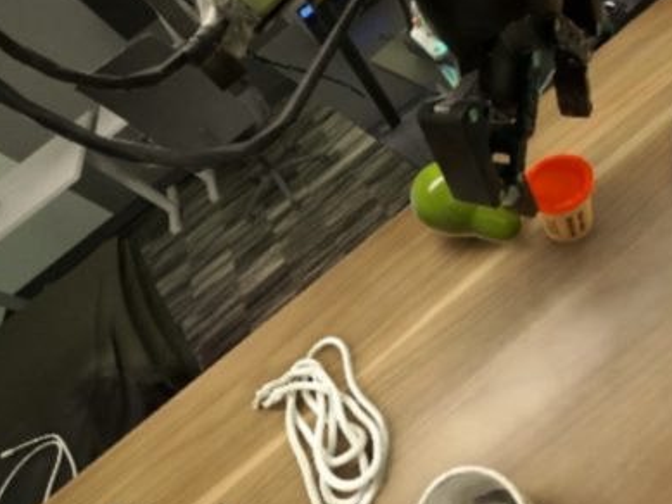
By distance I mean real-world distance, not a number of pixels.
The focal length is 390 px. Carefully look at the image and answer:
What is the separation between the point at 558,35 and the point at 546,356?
7.88 inches

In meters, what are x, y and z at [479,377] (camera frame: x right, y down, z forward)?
(0.109, 0.093, 0.265)

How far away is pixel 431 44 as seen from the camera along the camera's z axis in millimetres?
738

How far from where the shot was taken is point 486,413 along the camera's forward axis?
0.818ft

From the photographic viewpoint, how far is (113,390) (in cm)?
80.6

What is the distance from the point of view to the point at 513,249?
0.977ft

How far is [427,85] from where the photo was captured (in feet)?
2.52

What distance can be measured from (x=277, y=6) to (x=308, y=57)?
1.14 m

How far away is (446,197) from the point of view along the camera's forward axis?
0.30m

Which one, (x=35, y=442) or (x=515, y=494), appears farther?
(x=35, y=442)

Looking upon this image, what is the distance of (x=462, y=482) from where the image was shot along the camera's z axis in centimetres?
19.7

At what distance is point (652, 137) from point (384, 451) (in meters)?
0.33

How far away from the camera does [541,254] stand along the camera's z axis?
0.28 meters

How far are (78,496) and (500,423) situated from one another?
0.43m

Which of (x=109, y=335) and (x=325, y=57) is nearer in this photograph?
(x=325, y=57)

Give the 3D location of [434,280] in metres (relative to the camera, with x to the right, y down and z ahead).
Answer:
(0.095, 0.026, 0.336)

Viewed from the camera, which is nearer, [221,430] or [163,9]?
[163,9]
